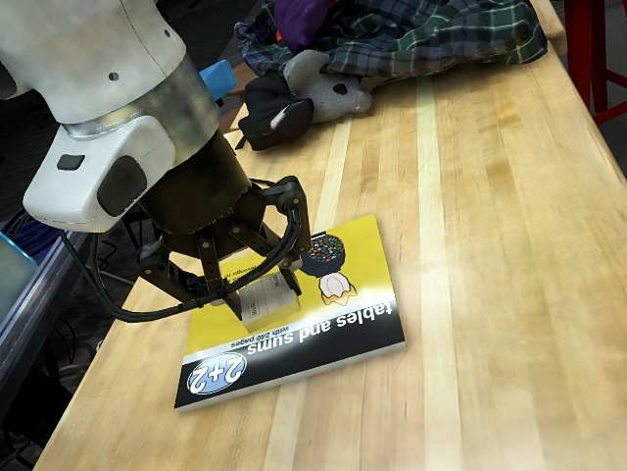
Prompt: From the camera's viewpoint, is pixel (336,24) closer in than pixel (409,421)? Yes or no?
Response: No.

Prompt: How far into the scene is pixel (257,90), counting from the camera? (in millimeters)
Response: 875 mm.

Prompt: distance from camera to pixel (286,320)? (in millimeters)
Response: 513 mm.

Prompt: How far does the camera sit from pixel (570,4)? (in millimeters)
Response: 1637 mm.

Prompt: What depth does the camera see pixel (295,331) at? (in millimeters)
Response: 497 mm.

